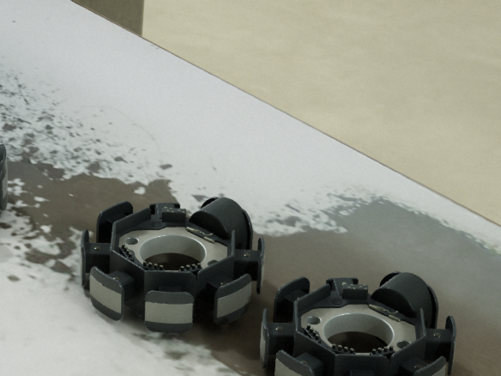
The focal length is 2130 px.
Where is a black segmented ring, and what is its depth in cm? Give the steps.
Pixel: (318, 363)
Opposite edges: (260, 352), (455, 341)
Size in pixels = sqrt((455 - 260)^2 + (352 - 341)^2) = 195 px
Real size ≈ 8.5 cm
Depth = focal length * real size / size in pixels = 2130 * 8.5 / 195 = 92.8 cm
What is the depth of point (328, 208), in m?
1.059
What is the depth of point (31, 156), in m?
1.084
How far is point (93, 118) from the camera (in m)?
1.124
